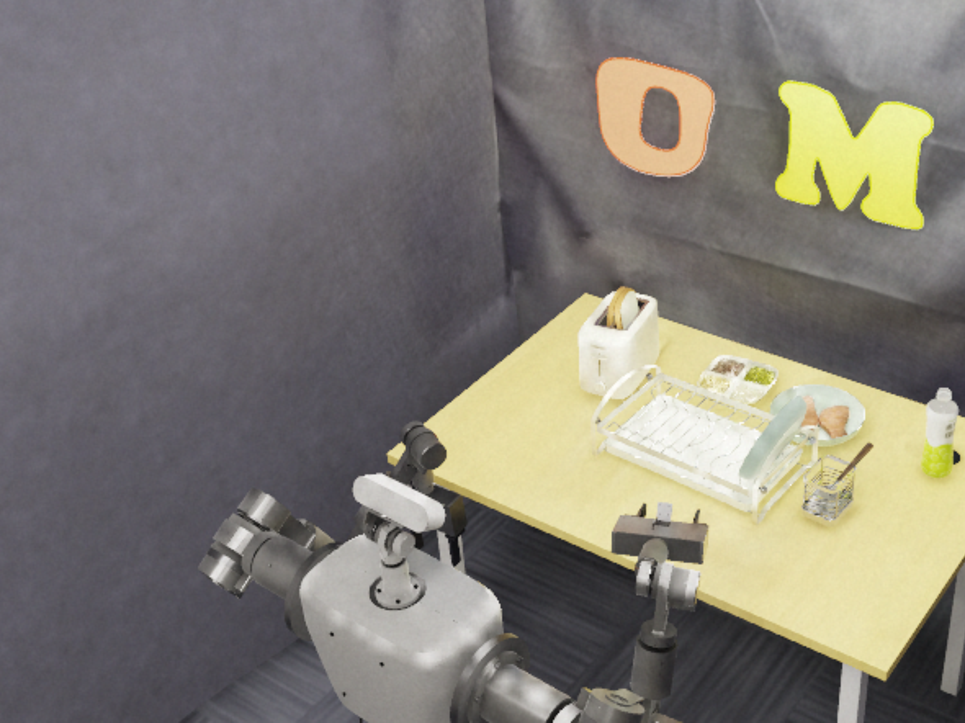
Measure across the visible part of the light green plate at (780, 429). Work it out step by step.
Physical size ≈ 20.4 cm
Opposite edges: (739, 477), (804, 401)
Apparent size = √((804 − 739)² + (477 − 401)²) = 100 px
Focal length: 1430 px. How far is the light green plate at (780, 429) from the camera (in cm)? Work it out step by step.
Depth = focal length × physical size ÷ apparent size = 1430 × 20.4 ÷ 100 = 291.7 cm
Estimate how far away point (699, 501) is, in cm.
300.6
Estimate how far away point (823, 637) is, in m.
2.664
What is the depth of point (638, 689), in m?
2.442
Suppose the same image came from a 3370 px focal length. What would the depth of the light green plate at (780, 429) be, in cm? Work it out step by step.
Depth = focal length × physical size ÷ apparent size = 3370 × 20.4 ÷ 100 = 687.5 cm
